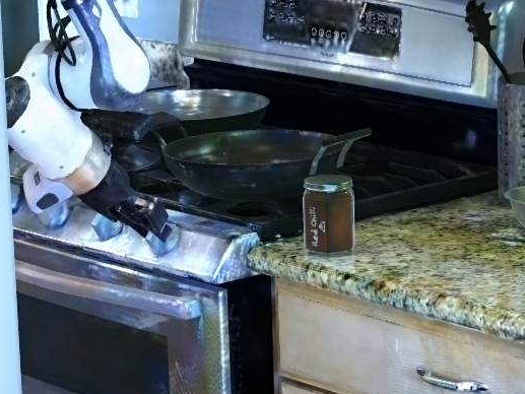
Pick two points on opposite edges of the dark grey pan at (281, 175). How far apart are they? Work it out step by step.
True span: about 26.6 cm
Opposite edges: (162, 152), (340, 167)
Span in pixels = sqrt((340 - 162)^2 + (167 - 152)^2) = 179 px
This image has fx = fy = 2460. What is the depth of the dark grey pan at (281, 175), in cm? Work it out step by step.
Depth = focal length * true span / span in pixels = 2460 * 26.6 / 179 = 365.6 cm
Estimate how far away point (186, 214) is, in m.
3.51
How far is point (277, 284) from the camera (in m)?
3.38
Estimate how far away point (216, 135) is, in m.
3.66
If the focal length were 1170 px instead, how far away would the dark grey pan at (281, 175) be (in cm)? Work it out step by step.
Depth = focal length * true span / span in pixels = 1170 * 26.6 / 179 = 173.9 cm
